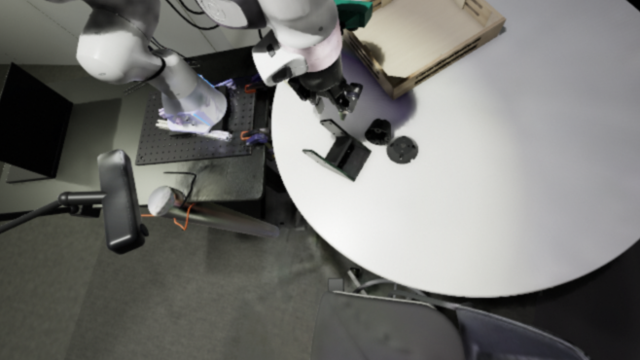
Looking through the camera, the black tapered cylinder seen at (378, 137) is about 66.2 centimetres away.
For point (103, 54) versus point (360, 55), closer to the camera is point (103, 54).
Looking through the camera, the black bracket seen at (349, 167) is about 65.8 centimetres away.
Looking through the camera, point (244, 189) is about 87.1 centimetres away.
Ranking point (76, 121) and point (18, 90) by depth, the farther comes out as point (76, 121).
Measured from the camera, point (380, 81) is 69.8 centimetres away.
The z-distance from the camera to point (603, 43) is 62.7 centimetres.
